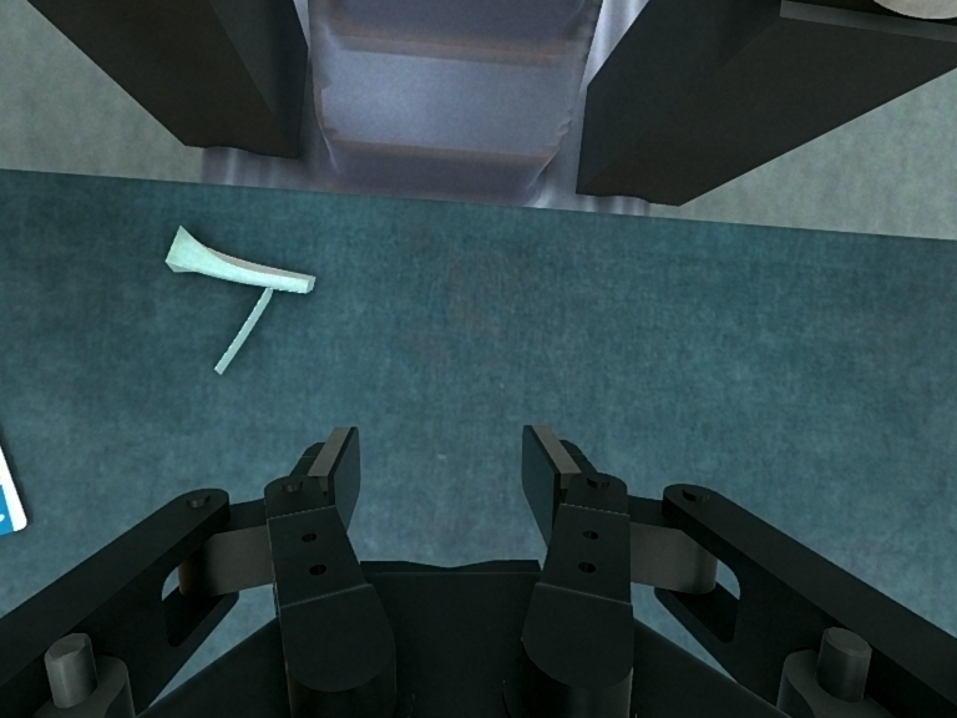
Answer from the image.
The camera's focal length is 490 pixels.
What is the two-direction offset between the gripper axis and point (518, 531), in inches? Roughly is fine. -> right: 2 in, then down: 4 in
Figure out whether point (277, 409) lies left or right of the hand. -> left
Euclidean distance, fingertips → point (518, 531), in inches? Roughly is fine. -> approx. 7 in
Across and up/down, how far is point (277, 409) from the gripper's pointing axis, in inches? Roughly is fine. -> left: 4 in, then down: 1 in
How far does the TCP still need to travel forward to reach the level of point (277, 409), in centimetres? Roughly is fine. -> approx. 13 cm
